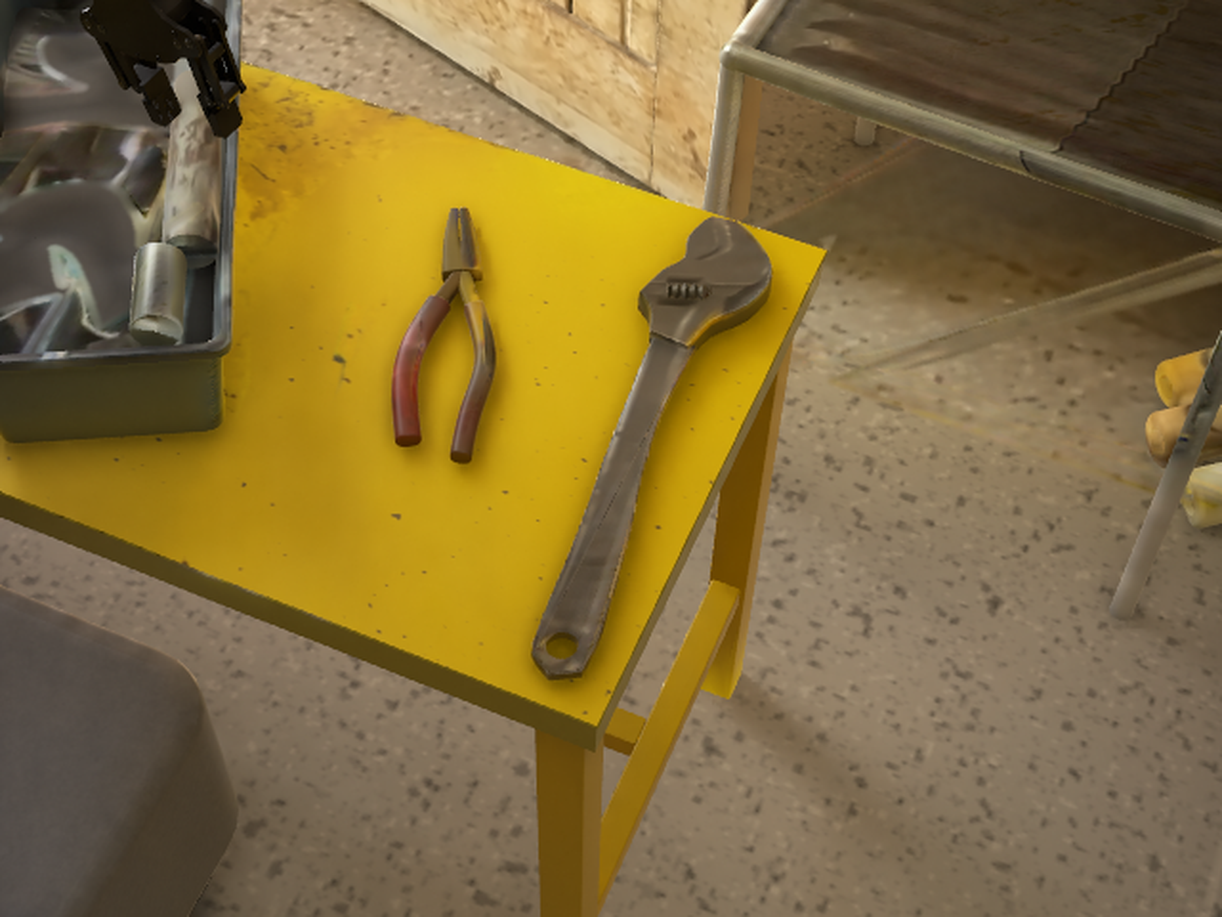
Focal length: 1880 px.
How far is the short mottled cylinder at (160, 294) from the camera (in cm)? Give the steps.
Actual size: about 2.9 cm
Edges: (131, 292), (184, 296)
Size in the image = sqrt((184 - 131)^2 + (296 - 292)^2) = 53 px
Distance from the camera = focal length * actual size / size in the image = 1880 * 2.9 / 53 = 102.9 cm
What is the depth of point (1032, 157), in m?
1.40
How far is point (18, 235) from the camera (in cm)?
114.0
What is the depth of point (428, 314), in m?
1.18
